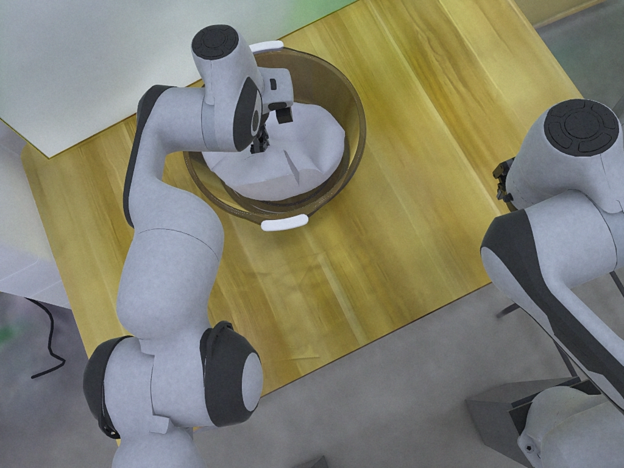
The surface at (179, 117) and the surface at (113, 416): which is further from the camera?
Answer: surface at (179, 117)
How far back from the lens is the surface at (556, 205), in cm? Leave out the unit.
Answer: 59.9
What's the distance from my viewpoint to the surface at (588, 376), in cm? Leave out the unit.
Answer: 55.2
What is the distance between the camera and the surface at (495, 443), in cm? Leave out the unit.
Answer: 152.7
Check if the surface at (8, 12) is closer to camera than the surface at (548, 301). True or false?
Answer: False
